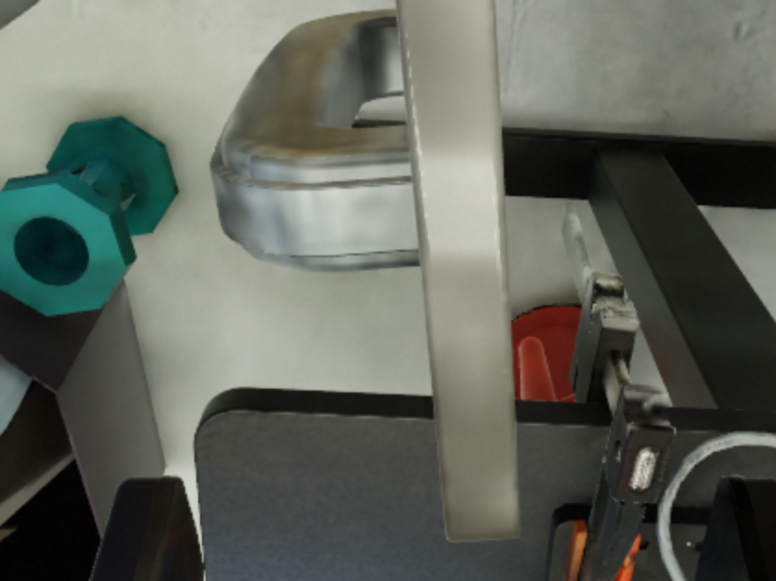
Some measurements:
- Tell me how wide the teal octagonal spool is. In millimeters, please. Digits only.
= 115
